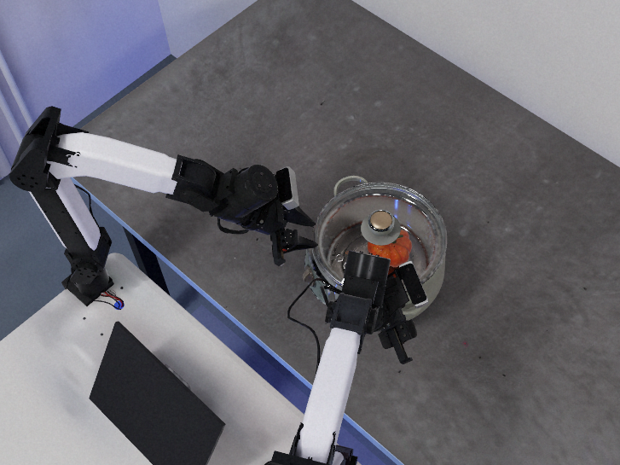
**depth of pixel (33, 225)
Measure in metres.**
2.71 m

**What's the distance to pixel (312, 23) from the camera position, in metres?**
2.07 m

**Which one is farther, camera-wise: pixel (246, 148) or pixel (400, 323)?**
pixel (246, 148)

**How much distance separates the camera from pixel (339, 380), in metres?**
1.13 m

